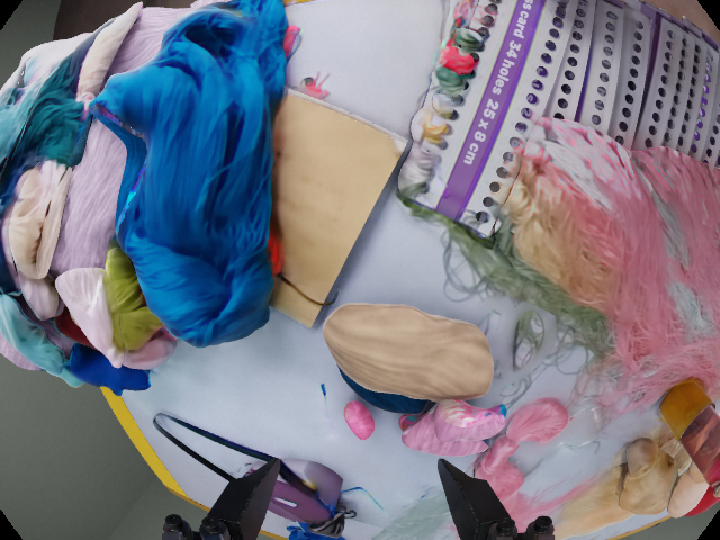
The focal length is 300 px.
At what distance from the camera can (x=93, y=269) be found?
192 mm

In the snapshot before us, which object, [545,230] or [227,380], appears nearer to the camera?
[545,230]

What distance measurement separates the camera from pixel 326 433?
37.6cm

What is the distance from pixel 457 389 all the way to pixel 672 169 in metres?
0.289

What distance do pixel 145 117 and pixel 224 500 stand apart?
22.5cm

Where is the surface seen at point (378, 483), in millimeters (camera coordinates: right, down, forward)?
(30, 349, 401)

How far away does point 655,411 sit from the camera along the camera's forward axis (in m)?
0.261

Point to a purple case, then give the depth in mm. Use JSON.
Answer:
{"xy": [322, 486], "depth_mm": 372}

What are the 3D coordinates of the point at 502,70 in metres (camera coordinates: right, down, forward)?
(0.114, -0.160, 0.183)

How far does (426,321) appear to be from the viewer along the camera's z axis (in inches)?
9.00

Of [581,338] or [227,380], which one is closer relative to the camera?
[581,338]

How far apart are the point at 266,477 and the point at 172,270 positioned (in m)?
0.159

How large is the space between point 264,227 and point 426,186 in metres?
0.139

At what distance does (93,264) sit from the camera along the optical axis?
0.640 feet

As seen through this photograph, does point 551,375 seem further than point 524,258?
Yes

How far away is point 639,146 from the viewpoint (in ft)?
0.532

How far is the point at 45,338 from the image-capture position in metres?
0.183

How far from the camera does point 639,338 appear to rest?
0.223 m
